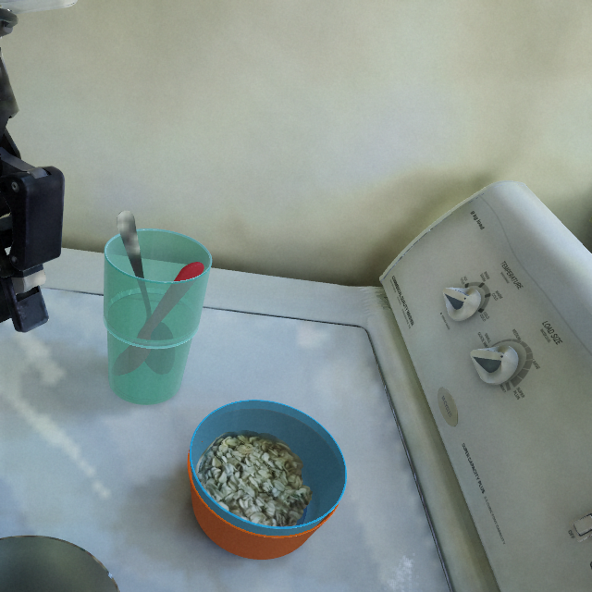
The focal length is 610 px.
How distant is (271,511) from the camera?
450 millimetres

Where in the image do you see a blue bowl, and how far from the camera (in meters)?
(311, 438), 0.497 meters

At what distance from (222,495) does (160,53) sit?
48.3 centimetres

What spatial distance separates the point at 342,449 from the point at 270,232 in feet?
1.154

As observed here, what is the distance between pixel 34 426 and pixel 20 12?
1.023ft

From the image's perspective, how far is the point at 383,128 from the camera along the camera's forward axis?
29.37 inches

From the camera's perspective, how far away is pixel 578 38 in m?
0.706

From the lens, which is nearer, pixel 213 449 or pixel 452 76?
pixel 213 449

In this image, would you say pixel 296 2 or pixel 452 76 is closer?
pixel 296 2

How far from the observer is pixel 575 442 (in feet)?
1.510

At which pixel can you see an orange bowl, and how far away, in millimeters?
[266, 547], 419 millimeters

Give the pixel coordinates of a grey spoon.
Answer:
(135, 257)

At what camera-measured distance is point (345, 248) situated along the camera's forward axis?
0.839m

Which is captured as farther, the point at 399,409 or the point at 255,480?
the point at 399,409

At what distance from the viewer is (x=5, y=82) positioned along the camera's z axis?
0.343 m

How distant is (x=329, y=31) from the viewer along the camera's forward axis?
2.220 ft

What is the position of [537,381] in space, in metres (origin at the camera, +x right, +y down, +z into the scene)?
(0.205, 0.073, 0.515)

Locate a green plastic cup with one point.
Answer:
[144, 334]

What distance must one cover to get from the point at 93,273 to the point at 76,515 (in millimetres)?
332

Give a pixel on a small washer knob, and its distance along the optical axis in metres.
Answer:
[487, 370], 0.551 metres

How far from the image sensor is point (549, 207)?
32.76 inches

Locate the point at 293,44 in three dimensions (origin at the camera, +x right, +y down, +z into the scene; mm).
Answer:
(-3, -282, 681)
